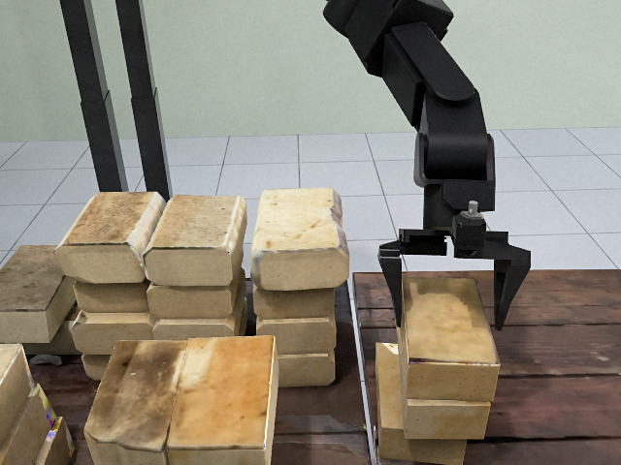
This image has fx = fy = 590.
What's the depth to the rectangular block at x=445, y=417? Answer in a sentence.
Relative to the camera, the rectangular block at x=445, y=417 sits at a depth of 57.7 cm.
Verify: the pale bevelled block at x=300, y=234 has smaller depth from the camera than the orange stained block at x=219, y=413. True or false?
False
Distance of the yellow block at x=461, y=351 from the lens? Answer in a sentence.
Seen from the camera, the yellow block at x=461, y=351 lies at a depth of 56.1 cm.
Estimate how far from the lens the spot at pixel x=172, y=381 is. Answer in a sentence.
In this image, the depth of the spot at pixel x=172, y=381 is roughly 53.2 cm.
Tell me the distance between the camera and the spot at pixel x=88, y=239. Answer in a sentence.
The depth of the spot at pixel x=88, y=239 is 65.0 cm.
What's the depth of the beige bevelled block at x=182, y=246 in this frame? Answer in a sentence.
Measured from the camera, the beige bevelled block at x=182, y=246 is 63.5 cm away.
